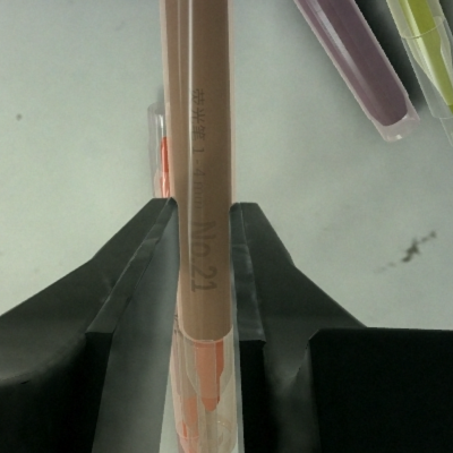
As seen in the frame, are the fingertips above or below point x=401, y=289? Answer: above
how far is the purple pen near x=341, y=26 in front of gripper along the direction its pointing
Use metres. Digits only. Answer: 0.056
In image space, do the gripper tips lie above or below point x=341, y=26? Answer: below
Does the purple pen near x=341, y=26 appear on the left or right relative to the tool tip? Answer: right
